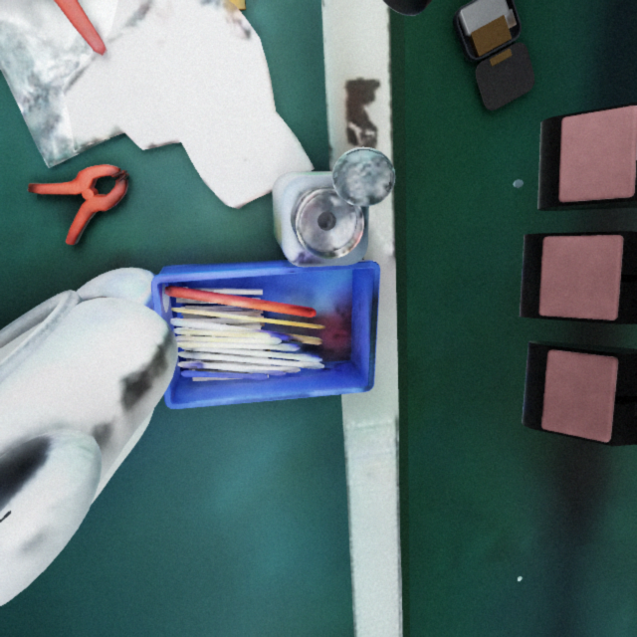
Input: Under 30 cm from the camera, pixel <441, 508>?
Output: nope
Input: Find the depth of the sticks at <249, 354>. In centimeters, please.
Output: 35 cm
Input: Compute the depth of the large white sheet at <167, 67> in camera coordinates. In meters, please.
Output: 0.32 m
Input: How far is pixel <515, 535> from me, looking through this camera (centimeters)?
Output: 47 cm
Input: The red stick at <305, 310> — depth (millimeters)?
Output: 352 mm
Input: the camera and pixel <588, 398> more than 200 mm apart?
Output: nope
